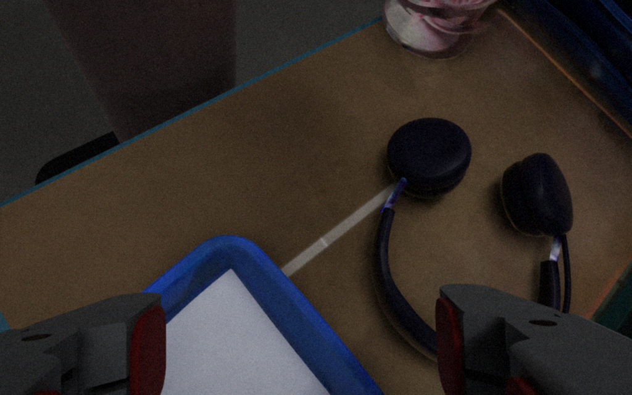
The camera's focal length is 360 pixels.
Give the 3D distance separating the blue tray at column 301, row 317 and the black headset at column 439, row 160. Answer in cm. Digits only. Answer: 15.0
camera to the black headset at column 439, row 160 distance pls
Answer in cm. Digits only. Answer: 27.0
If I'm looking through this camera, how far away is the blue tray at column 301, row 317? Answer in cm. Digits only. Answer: 22.4
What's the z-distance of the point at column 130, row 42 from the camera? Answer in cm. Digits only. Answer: 27.1
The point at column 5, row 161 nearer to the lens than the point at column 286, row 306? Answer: No.
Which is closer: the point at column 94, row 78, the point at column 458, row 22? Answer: point at column 94, row 78
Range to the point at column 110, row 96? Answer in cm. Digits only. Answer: 34.0
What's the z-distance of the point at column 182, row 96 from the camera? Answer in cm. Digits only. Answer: 34.2
